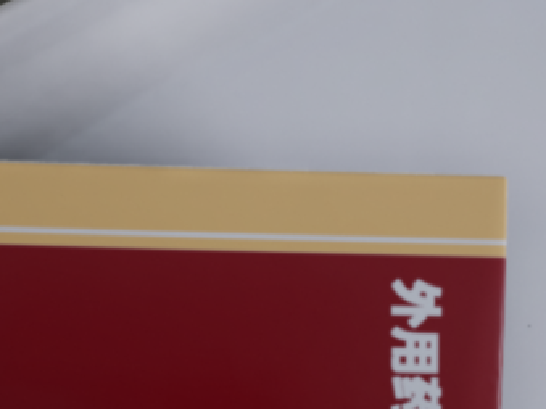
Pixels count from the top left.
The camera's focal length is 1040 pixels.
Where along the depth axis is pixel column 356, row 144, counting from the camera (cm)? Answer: 16.1
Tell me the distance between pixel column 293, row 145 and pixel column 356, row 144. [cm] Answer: 1.0
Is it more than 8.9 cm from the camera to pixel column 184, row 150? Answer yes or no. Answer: yes
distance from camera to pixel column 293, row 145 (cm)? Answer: 16.0
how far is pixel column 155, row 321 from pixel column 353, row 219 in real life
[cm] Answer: 2.2
